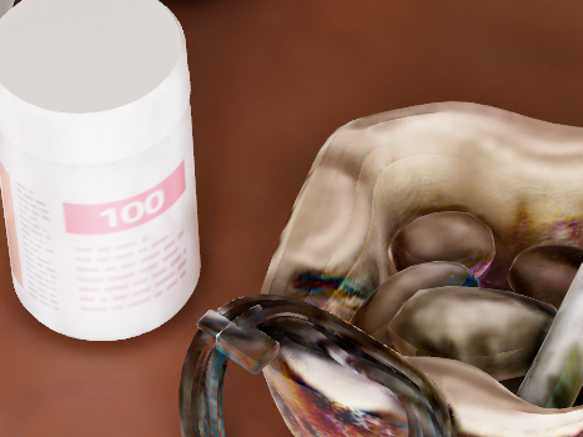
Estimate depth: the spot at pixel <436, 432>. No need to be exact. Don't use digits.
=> Seventy-nine centimetres
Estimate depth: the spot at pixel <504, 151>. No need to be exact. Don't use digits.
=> Eighty-six centimetres
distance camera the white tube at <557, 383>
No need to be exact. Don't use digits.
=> Eighty-two centimetres
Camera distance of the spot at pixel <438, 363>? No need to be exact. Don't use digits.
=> Eighty-one centimetres
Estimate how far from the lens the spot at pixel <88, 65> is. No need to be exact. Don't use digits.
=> Eighty-three centimetres
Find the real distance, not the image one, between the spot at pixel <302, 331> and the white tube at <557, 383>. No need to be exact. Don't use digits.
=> Seven centimetres
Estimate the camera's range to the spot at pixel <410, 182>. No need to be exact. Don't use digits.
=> Eighty-eight centimetres
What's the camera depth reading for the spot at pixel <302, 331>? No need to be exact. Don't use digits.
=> Eighty-one centimetres
